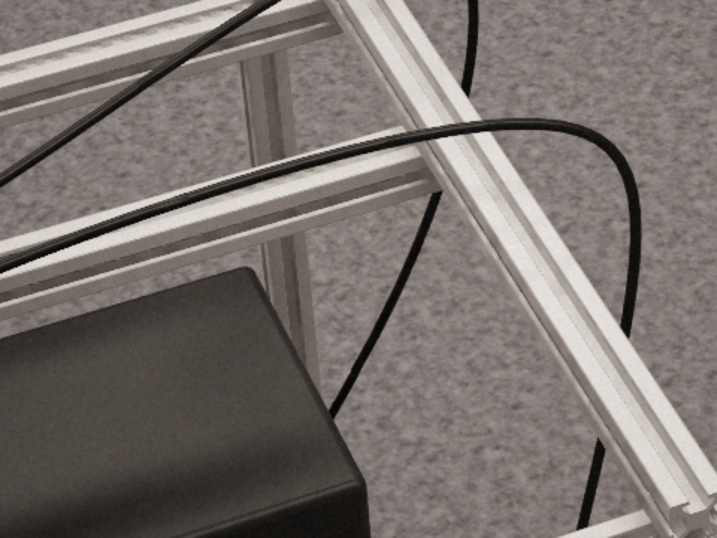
Query: how far away is the spot at pixel [459, 380] from the spot at pixel [363, 23]
Answer in centimeters. Leave out the unit.
Result: 73
Query: Roughly how far is the spot at pixel [457, 399] from the spot at pixel [414, 465] in the actual scene, in centimeters? Leave out the unit.
Result: 6
Query: So which is further, the spot at pixel [314, 356] or the spot at pixel [631, 163]?
Result: spot at pixel [631, 163]
Query: What's the range from the camera to the spot at pixel [459, 380], in centimeters? Leave out the unit.
Result: 174
